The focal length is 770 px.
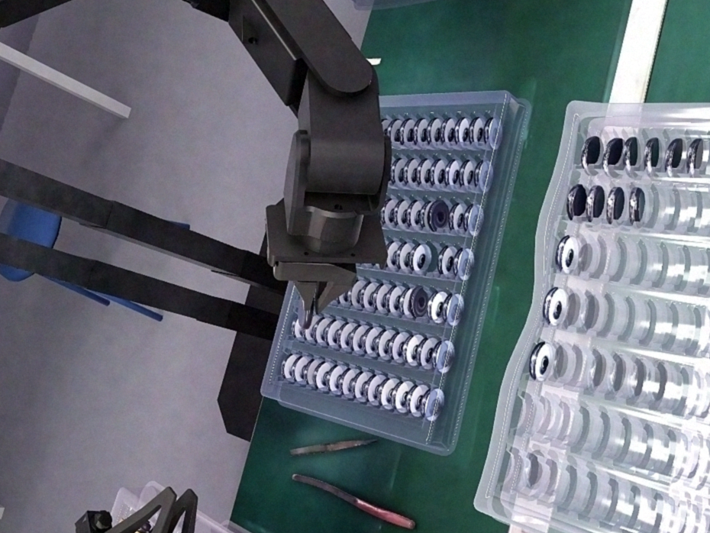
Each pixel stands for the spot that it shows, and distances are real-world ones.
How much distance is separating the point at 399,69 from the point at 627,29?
31.1cm

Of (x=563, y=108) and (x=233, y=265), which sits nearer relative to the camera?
(x=563, y=108)

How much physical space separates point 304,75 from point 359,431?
1.567ft

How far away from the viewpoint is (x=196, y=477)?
7.021ft

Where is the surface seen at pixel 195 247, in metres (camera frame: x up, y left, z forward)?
(0.033, 0.269, 1.287)

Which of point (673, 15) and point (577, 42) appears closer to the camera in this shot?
point (673, 15)

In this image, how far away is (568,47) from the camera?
905 millimetres

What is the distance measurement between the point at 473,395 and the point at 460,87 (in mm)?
393

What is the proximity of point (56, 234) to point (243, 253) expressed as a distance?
95.3 centimetres

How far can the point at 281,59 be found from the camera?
62.3cm

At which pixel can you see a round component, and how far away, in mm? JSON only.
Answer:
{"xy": [542, 353], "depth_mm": 745}

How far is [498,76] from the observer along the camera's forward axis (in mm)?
955

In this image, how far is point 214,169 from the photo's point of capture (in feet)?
8.01

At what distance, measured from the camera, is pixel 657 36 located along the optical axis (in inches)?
33.08

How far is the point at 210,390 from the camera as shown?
7.204ft

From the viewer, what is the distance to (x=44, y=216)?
6.931 ft

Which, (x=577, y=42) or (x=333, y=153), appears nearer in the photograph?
(x=333, y=153)

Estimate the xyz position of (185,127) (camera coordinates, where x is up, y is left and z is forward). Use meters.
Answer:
(0.470, 0.576, 2.593)
